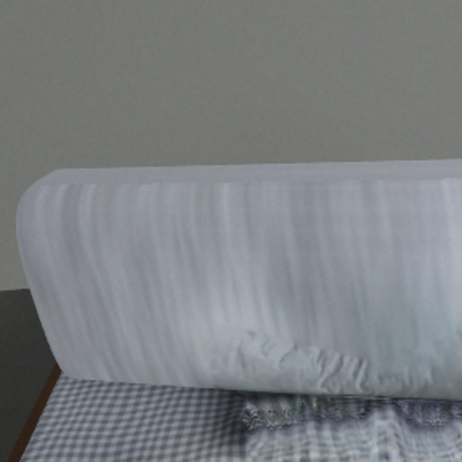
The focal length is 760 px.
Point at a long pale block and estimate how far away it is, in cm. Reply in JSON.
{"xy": [209, 286], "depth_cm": 129.5}
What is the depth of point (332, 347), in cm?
128.6
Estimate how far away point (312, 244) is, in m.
1.208
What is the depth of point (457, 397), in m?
1.282
